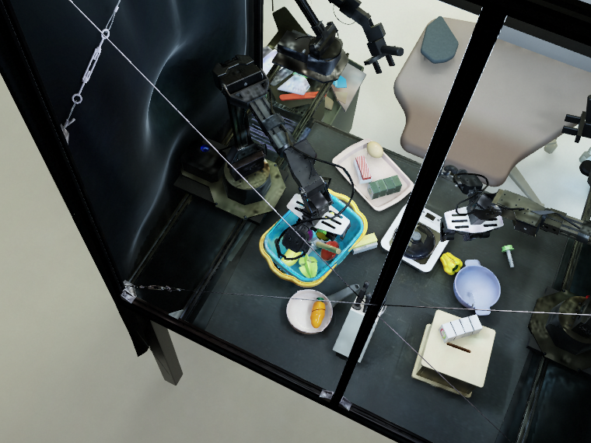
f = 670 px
camera to the periwinkle blue pot near (483, 295) distance pls
Use m. -> ~1.78m
From this vantage point, how far off is the spot at (211, 297)? Use m. -> ~1.74m
Which of the spot at (336, 38) or the spot at (515, 341) is the shorter distance from the camera? -> the spot at (515, 341)
Depth reading at the spot at (472, 347)? Use m. -> ~1.60m
What's the camera's distance to the spot at (187, 78)? Use m. -> ~1.70m
camera to the spot at (208, 36) distance pls
Use m. -> ~1.62m
Could you estimate how far the spot at (456, 381) is from the camera? Use m. -> ~1.60m
need distance the spot at (211, 297) to the periwinkle blue pot near (483, 295)
Use m. -> ~0.72m
